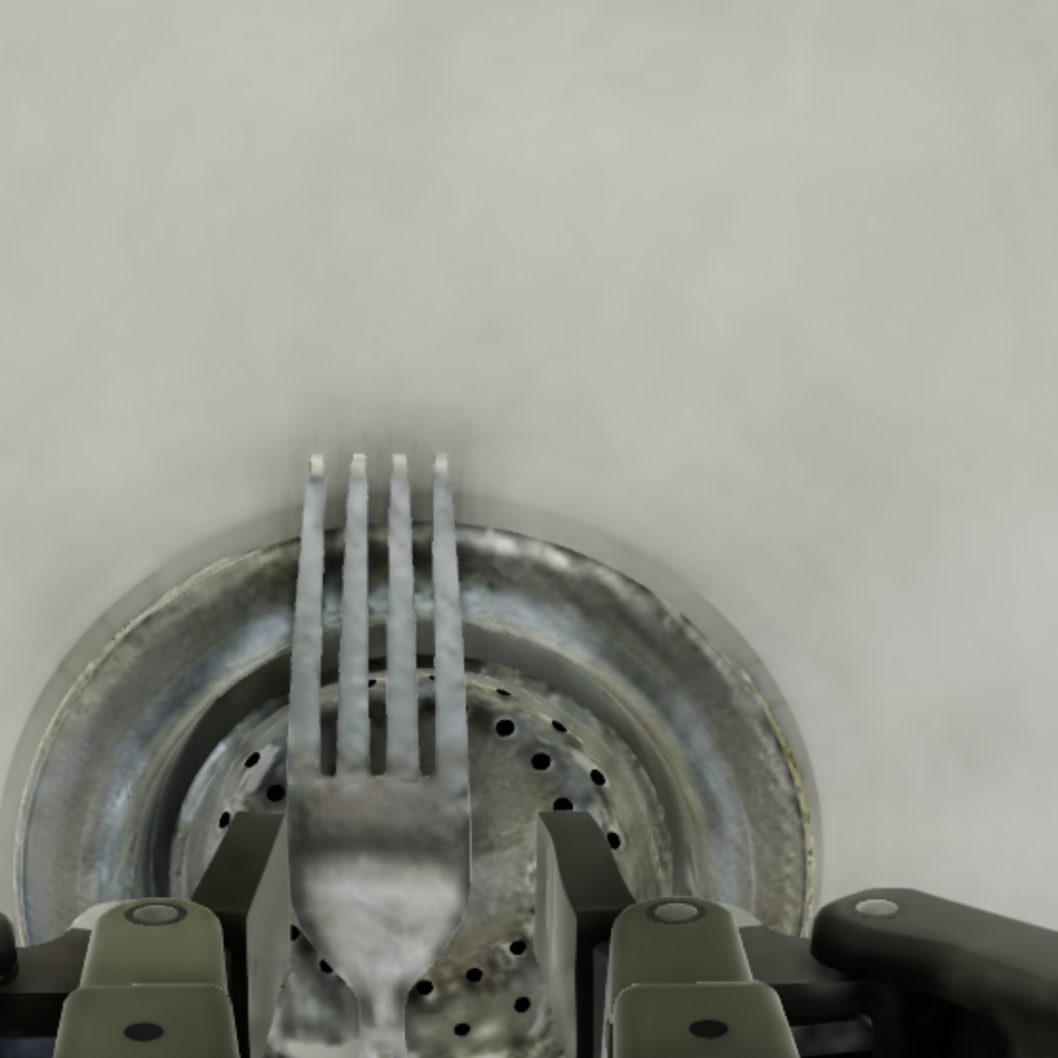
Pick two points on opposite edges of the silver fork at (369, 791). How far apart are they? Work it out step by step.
Actual size ≈ 2.6 cm
Edge pixels: (286, 791), (469, 791)
Size in the image = 469 − 286 = 183 px
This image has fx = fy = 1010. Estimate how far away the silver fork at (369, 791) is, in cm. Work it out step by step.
Distance from the camera = focal length × actual size ÷ size in the image = 1010 × 2.6 ÷ 183 = 14.3 cm
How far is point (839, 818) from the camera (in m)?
0.127
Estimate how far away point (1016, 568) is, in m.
0.127
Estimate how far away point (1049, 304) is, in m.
0.129
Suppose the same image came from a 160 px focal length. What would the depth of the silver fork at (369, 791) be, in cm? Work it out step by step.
Distance from the camera = focal length × actual size ÷ size in the image = 160 × 2.6 ÷ 183 = 2.3 cm
